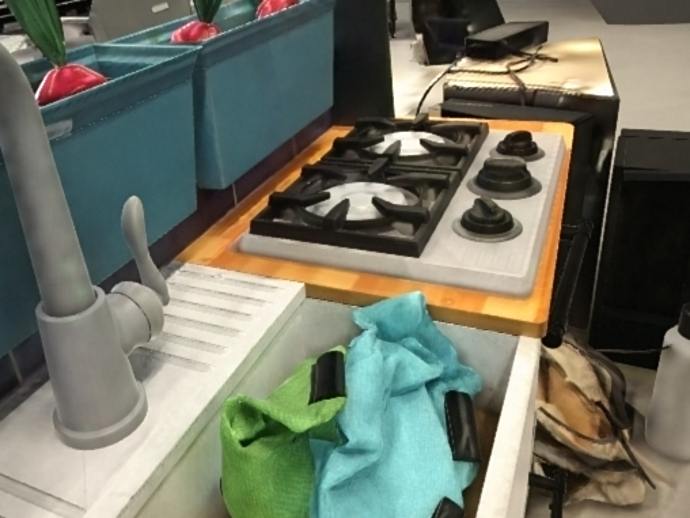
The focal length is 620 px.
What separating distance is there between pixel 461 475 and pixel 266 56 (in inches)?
13.77

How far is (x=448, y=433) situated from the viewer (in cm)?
40.9

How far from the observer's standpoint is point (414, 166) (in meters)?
0.563

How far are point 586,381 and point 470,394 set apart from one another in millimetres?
643

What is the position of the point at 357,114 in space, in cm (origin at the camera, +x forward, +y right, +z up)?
(74.6, 1.5, 17.6)

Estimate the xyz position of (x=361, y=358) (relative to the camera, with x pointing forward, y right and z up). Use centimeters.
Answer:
(37.9, 0.9, -5.9)

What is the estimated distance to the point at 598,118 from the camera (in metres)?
1.099

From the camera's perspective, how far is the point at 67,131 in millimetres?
311

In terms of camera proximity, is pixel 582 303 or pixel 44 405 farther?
pixel 582 303

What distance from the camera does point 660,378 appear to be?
0.989 meters

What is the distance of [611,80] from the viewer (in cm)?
116.3

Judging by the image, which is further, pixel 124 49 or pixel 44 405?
pixel 124 49

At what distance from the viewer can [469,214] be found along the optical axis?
473 millimetres

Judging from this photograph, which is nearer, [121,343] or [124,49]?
[121,343]

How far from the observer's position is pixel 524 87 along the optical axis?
113.0 centimetres

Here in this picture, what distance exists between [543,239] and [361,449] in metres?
0.228

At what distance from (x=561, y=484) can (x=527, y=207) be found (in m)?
0.435
